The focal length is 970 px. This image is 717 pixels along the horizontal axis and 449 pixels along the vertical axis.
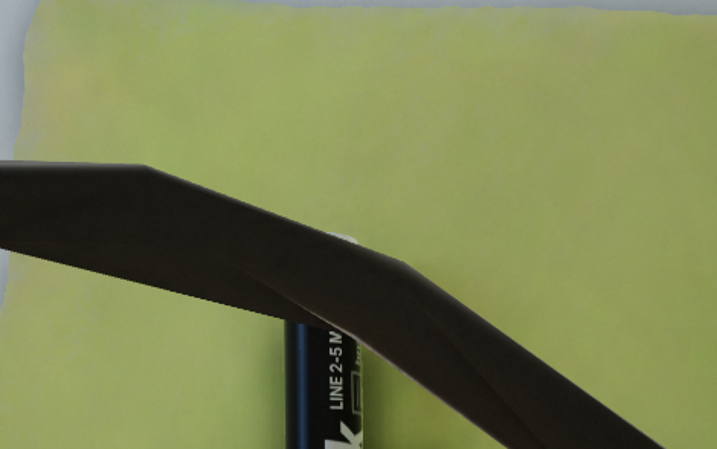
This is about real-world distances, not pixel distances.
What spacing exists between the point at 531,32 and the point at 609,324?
0.268 feet

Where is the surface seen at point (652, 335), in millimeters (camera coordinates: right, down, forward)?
(72, 27, 240)

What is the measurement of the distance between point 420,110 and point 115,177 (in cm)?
21.7

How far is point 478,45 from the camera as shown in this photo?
26.4cm

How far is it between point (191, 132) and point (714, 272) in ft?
0.45

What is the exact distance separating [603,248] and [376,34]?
0.271ft

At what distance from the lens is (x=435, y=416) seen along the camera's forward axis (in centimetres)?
23.2

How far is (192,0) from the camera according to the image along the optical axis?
26.5 cm

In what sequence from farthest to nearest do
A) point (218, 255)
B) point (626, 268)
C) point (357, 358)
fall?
point (626, 268) → point (357, 358) → point (218, 255)

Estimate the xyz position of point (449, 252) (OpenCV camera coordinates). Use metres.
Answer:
(0.023, 0.007, 0.245)

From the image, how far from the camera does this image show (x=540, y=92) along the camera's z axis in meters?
0.26

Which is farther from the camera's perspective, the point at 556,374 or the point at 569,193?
the point at 569,193

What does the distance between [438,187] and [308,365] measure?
0.206ft

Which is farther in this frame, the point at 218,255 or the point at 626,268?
the point at 626,268

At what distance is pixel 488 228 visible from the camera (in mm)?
247

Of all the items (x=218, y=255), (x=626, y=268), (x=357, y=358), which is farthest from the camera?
(x=626, y=268)

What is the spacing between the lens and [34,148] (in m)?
0.25

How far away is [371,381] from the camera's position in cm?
23.4

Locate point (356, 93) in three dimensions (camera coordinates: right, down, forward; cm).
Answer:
(-0.1, -3.5, 25.8)

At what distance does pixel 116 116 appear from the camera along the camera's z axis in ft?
0.83

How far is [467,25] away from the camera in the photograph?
0.871 feet

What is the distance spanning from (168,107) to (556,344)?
0.381ft

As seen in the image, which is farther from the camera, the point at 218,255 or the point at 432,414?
the point at 432,414
